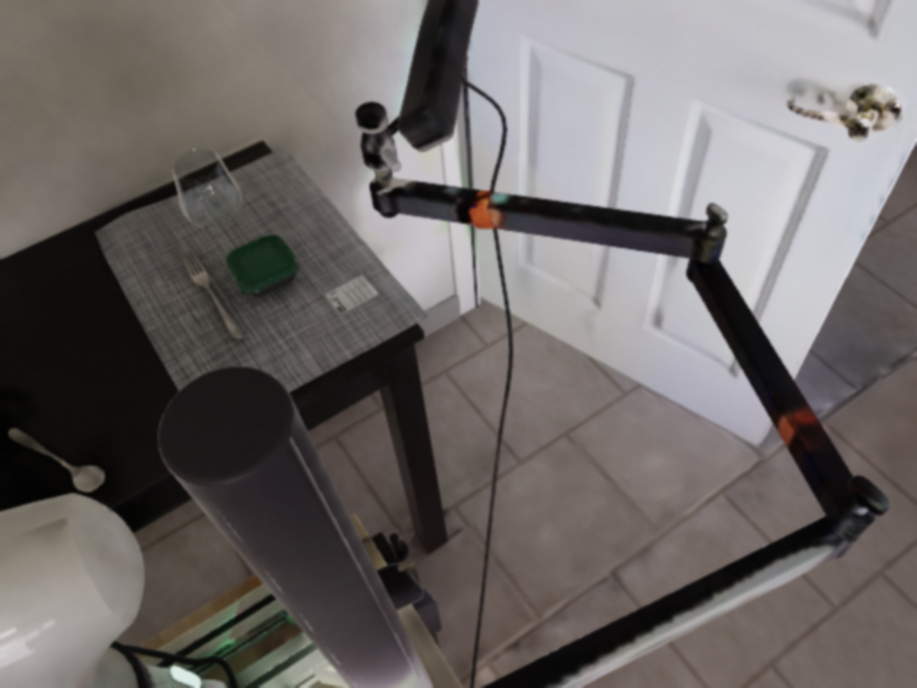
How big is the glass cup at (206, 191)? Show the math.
Physical size ≈ 11.9 cm
Edge pixels: (186, 150), (224, 226)
Apparent size = √((224 − 186)² + (226 − 150)²) = 85 px
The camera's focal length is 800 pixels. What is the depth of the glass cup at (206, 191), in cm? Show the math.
Depth = focal length × physical size ÷ apparent size = 800 × 11.9 ÷ 85 = 112.0 cm
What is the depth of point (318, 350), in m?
1.079
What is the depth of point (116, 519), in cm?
52.0
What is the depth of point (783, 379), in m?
0.543
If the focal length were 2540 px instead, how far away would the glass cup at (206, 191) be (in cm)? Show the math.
Depth = focal length × physical size ÷ apparent size = 2540 × 11.9 ÷ 85 = 355.6 cm
